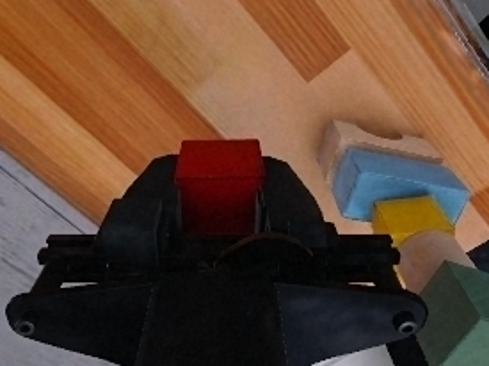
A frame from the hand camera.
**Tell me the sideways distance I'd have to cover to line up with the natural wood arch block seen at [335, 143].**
Right 6.2 centimeters.

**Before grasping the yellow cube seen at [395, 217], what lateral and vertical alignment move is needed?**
Right 8.2 centimeters and down 3.8 centimeters.

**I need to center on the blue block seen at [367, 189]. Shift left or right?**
Right.

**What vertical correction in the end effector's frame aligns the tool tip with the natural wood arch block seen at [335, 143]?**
Down 2.1 centimeters.

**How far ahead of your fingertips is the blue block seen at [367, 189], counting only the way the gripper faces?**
5.0 centimeters.

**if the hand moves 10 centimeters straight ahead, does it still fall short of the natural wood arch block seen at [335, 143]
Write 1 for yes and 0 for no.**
0

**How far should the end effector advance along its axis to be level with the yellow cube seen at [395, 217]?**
3.4 centimeters.

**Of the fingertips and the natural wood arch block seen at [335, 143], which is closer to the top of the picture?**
The natural wood arch block seen at [335, 143].

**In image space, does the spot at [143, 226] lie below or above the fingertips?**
Below.

